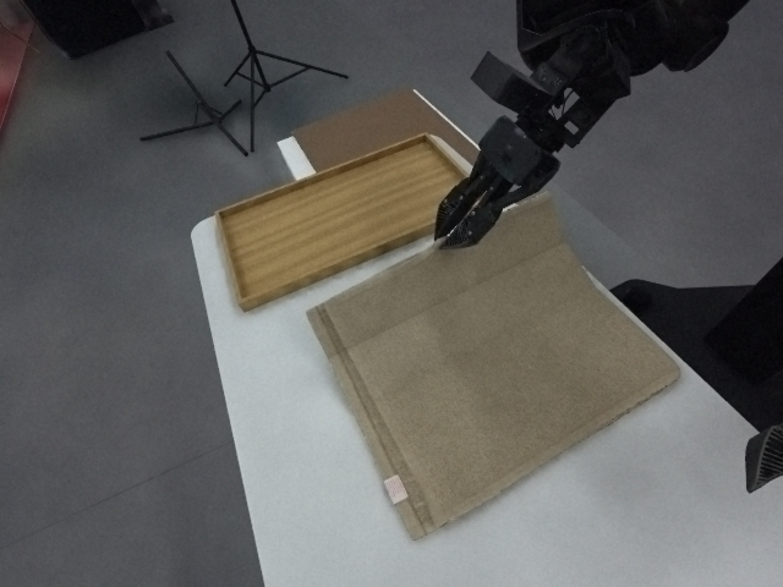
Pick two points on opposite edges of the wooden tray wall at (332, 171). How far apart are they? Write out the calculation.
Physical span ~ 46.3 cm
Edges: (220, 214), (425, 137)
Apparent span = sqrt((425 - 220)**2 + (214 - 137)**2) = 219 px
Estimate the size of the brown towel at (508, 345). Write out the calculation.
Physical span ~ 40.0 cm
Edges: (359, 426), (603, 294)
Apparent span = sqrt((603 - 359)**2 + (426 - 294)**2) = 277 px
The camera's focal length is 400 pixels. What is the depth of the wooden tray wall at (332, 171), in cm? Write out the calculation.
Depth = focal length * physical span / apparent span = 400 * 46.3 / 219 = 84.6 cm
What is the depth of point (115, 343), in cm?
168.5
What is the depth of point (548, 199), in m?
0.598
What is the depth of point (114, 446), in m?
1.414
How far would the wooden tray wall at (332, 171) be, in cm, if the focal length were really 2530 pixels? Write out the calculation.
Depth = focal length * physical span / apparent span = 2530 * 46.3 / 219 = 534.9 cm
